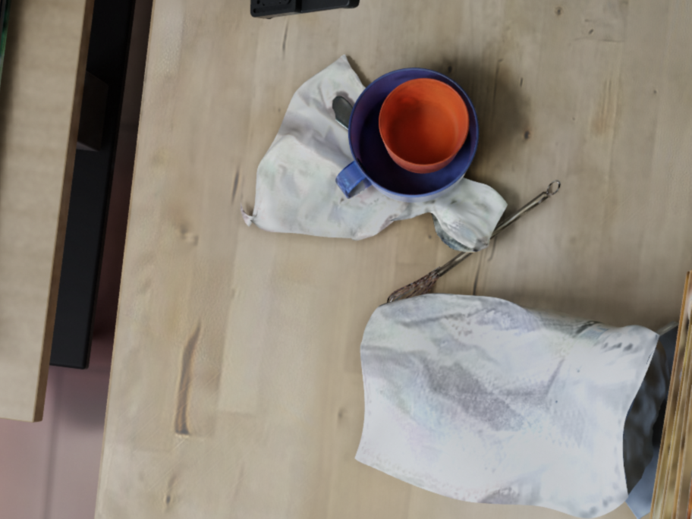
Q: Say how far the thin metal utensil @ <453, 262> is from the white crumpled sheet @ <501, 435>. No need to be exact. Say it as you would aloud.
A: eighteen centimetres
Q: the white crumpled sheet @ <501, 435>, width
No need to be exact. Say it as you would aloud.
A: sixteen centimetres
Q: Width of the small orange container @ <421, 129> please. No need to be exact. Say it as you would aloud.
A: eight centimetres
